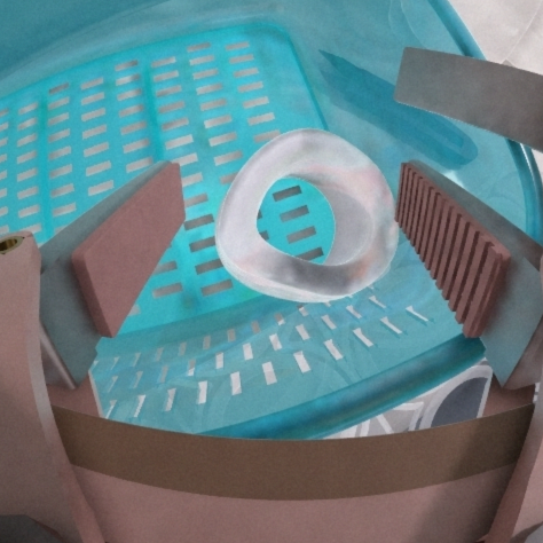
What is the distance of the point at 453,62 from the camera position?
0.078m

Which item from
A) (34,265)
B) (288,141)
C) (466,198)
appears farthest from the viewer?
(288,141)

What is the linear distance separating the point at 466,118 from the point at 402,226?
39mm

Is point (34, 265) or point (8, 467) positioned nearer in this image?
point (8, 467)

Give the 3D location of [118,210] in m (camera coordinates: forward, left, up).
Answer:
(0.066, 0.033, 0.012)

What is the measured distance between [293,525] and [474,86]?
0.107 metres

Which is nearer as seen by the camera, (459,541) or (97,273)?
(459,541)

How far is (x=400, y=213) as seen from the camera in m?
0.097

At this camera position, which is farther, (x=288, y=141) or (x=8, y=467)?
(x=288, y=141)

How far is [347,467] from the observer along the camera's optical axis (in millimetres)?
22

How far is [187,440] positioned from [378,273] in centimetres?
10.1

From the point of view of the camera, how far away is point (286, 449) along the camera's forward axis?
0.92 inches

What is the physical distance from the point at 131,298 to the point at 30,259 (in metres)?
0.032

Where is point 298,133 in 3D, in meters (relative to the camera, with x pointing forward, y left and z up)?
(0.115, -0.010, 0.050)

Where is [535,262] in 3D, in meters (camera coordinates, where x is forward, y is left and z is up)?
(0.041, -0.041, -0.001)

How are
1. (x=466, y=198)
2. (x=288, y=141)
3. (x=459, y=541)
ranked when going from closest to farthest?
1. (x=459, y=541)
2. (x=466, y=198)
3. (x=288, y=141)

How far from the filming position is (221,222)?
0.110m

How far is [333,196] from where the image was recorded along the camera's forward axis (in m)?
0.141

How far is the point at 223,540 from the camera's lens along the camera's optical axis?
17mm

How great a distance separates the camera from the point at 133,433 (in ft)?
0.079

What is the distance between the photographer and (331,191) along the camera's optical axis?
0.462ft
